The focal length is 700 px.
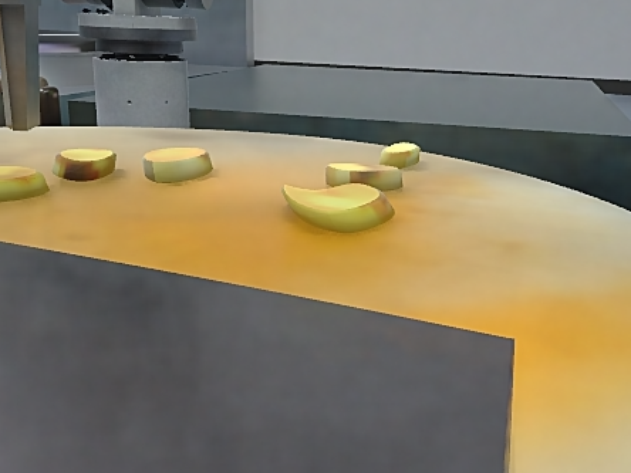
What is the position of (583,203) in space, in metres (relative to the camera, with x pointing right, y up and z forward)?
(0.092, 0.011, 0.234)

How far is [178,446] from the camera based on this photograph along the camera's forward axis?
0.298 feet

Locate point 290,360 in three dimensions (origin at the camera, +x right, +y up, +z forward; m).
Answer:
(-0.004, -0.020, 0.116)

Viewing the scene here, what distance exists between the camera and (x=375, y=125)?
1141mm

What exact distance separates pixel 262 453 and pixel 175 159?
17.7 centimetres

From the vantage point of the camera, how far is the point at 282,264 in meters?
0.171

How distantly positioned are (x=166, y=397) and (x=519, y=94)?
5.143ft

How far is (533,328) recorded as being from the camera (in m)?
0.136

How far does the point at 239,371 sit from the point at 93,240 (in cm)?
9.0

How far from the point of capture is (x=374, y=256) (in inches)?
6.99

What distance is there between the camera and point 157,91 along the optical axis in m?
0.773

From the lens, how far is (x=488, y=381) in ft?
0.370

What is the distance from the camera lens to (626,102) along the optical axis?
5.657 ft

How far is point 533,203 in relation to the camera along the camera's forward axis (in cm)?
23.2

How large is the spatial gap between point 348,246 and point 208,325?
0.066m

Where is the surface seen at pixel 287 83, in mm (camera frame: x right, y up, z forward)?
(-61, 363, 1676)

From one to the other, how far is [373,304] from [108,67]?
0.686m
